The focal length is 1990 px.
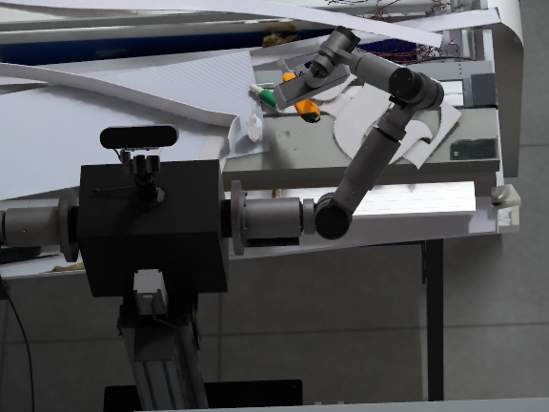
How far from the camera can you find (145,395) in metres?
4.136

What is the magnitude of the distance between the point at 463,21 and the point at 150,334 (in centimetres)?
121.9

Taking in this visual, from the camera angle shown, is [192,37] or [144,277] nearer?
[144,277]

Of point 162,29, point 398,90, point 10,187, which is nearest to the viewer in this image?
point 398,90

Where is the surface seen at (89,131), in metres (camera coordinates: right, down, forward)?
(-0.433, -0.175, 4.639)

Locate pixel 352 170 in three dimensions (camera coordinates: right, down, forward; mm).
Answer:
(156, -72, 3997)

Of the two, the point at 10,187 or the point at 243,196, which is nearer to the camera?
the point at 243,196

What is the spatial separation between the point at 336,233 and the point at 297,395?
102.0cm

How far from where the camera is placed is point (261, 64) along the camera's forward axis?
4815 mm

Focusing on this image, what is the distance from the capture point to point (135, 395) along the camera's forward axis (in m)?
4.998

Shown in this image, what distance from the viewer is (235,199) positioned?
4044 millimetres

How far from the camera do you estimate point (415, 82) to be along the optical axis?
12.863ft

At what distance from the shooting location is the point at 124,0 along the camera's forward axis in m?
4.886

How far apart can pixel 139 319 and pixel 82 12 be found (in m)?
1.135

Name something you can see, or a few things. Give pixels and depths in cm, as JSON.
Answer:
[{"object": "orange utility knife", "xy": [309, 109], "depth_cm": 446.4}, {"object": "white strip", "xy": [440, 26], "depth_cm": 476.1}]

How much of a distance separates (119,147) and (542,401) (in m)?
0.962

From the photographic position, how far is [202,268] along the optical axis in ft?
13.455

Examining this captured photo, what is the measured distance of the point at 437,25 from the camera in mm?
4764
